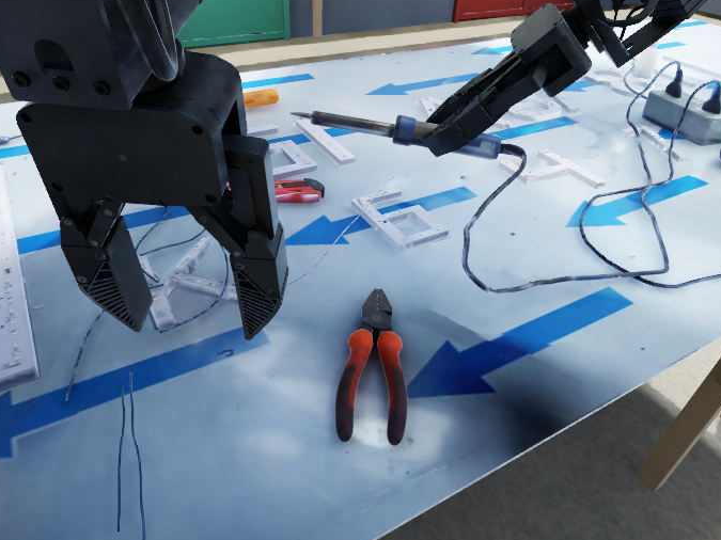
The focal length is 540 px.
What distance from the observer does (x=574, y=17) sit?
1.603 ft

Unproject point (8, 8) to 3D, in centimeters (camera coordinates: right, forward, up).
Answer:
(-10.7, 16.6, 7.9)

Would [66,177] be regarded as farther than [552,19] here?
No

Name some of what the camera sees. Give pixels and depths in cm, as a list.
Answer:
- blue soldering iron (403, 130): 57.0 cm
- red utility knife (312, 194): 66.3 cm

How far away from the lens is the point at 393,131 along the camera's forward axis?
0.583 m

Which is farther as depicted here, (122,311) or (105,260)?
(122,311)

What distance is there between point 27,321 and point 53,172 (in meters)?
0.293

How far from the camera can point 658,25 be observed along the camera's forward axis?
0.494m

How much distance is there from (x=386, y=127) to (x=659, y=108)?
1.931 ft

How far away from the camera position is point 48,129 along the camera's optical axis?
22.2 centimetres

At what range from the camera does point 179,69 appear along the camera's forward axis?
217 mm

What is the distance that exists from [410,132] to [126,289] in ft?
1.152

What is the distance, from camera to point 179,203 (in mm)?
246

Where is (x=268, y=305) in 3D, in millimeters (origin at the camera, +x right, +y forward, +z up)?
(-53, 316, -21)

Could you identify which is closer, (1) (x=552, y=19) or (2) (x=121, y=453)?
(2) (x=121, y=453)

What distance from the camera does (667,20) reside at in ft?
1.593

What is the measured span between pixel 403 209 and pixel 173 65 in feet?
1.583

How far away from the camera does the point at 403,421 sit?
404 millimetres
